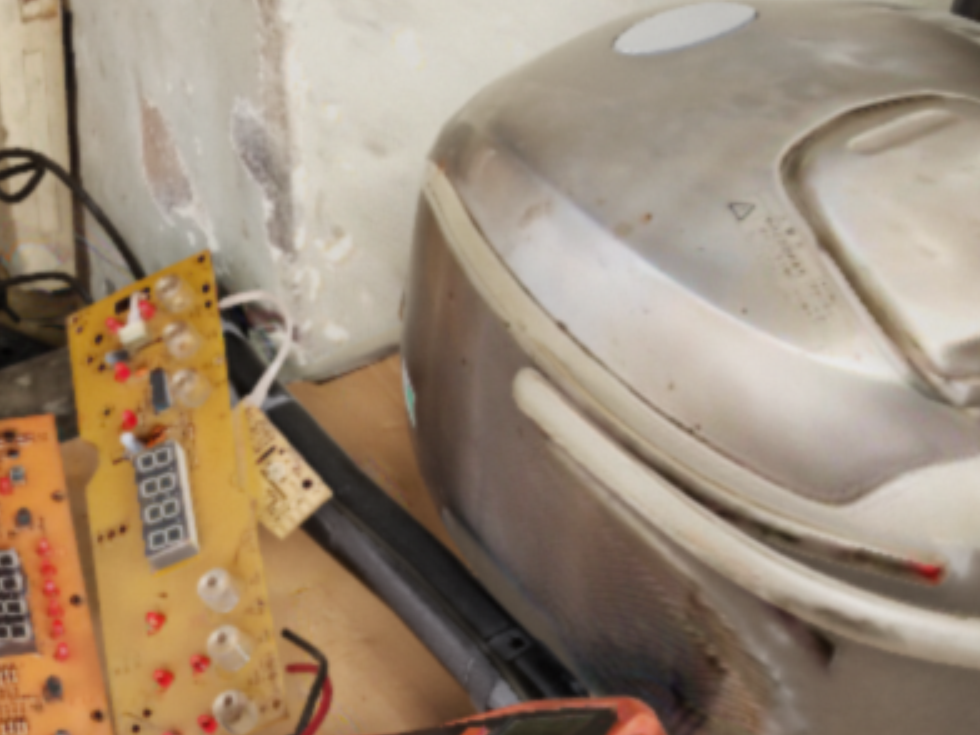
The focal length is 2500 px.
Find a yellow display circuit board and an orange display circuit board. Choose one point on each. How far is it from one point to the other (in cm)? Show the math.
Yellow display circuit board: at (171, 583), depth ≈ 98.0 cm
Orange display circuit board: at (21, 686), depth ≈ 97.1 cm
Offset in the image plane ≈ 7.0 cm
Depth offset = 98.0 - 97.1 = 0.9 cm
Total distance = √(offset in the image plane² + depth offset²) = √(7.0² + 0.9²) = 7.1 cm
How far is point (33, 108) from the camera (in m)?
1.296
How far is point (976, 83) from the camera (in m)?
0.920
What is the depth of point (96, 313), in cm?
109.2
